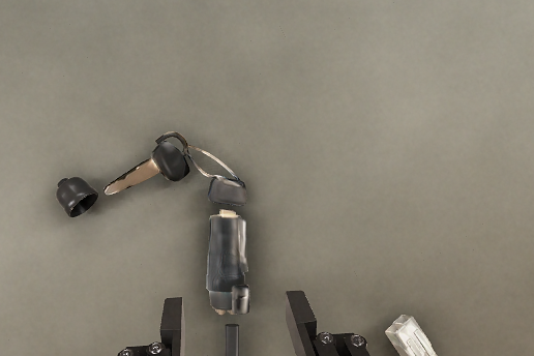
1. check: width of the black cap < 3.6cm?
Yes
2. How far does the camera sit from the dark grey cylinder at 231,284? (Unit: centimetres) Just the number.
21.5
